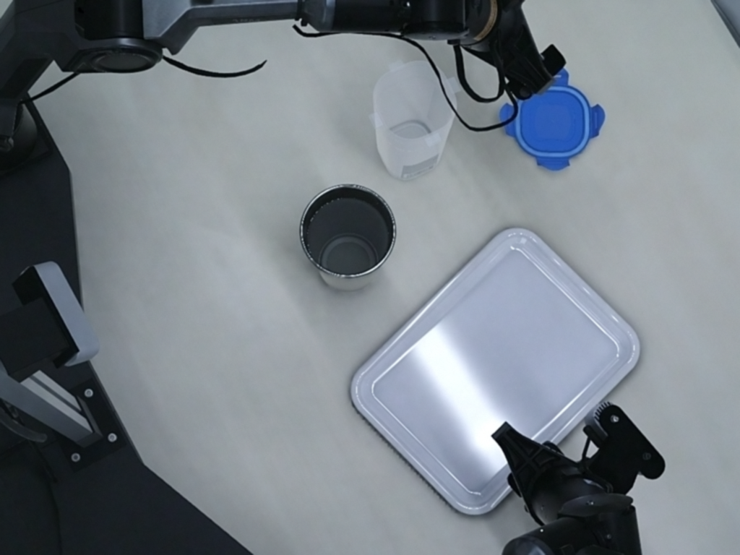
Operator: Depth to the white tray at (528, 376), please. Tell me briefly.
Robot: Roughly 162cm from the viewpoint.
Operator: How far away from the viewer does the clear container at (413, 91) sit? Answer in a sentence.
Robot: It's about 159cm away.
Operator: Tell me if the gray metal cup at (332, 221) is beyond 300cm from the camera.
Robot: No.
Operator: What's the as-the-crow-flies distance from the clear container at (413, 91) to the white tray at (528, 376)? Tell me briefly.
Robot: Estimated: 31cm.
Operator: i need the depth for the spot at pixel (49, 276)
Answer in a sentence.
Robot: The camera is 112cm from the spot at pixel (49, 276).
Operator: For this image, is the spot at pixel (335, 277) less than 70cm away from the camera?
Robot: No.
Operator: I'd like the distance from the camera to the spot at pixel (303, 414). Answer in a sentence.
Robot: It's roughly 161cm from the lens.
